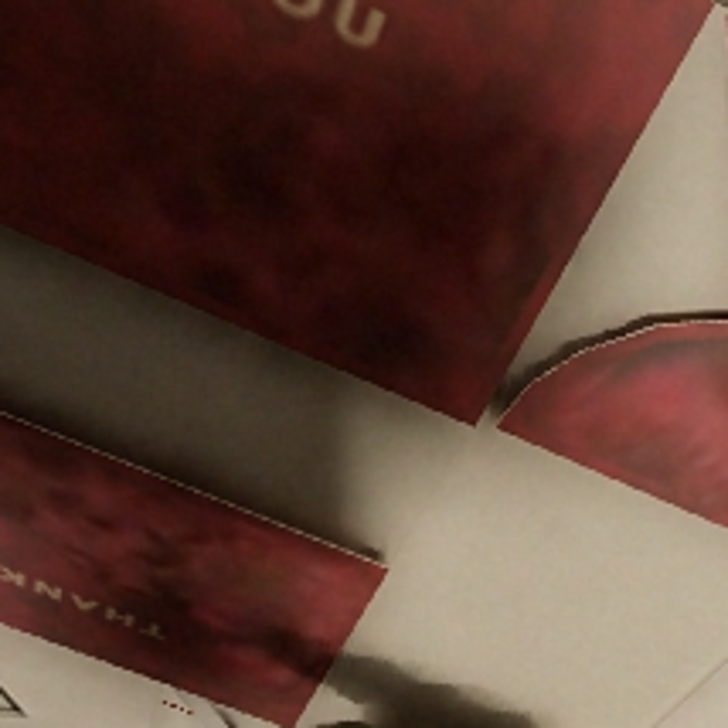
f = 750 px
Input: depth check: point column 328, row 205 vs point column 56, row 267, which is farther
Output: point column 56, row 267
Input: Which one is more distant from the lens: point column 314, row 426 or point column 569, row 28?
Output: point column 314, row 426
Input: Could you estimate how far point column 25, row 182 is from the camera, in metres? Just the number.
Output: 0.116
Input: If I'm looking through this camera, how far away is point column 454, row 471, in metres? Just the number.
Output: 0.134
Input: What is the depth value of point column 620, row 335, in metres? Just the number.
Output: 0.111
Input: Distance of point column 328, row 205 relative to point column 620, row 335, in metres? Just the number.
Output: 0.048
